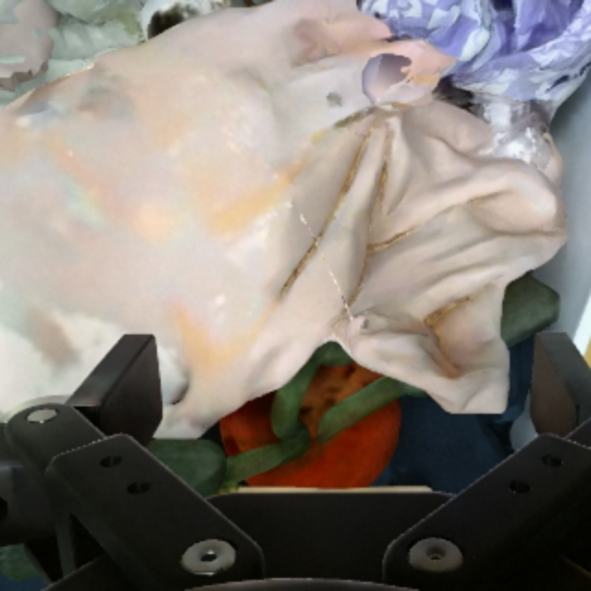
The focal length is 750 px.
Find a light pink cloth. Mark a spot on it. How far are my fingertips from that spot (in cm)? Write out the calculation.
Where the fingertips would meet: pixel (346, 354), depth ≈ 18.7 cm
Light pink cloth: pixel (237, 220), depth ≈ 23.9 cm
Forward = object depth - fingertip depth = 23.9 - 18.7 = 5.2 cm
Right of the fingertips ≈ -3.6 cm
Down from the fingertips ≈ -3.9 cm
Straight-line distance = √(forward² + right² + down²) = √(5.2² + (-3.6)² + (-3.9)²) = 7.4 cm
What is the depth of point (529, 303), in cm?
29.5
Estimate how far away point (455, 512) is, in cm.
9.3
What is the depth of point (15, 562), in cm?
23.8
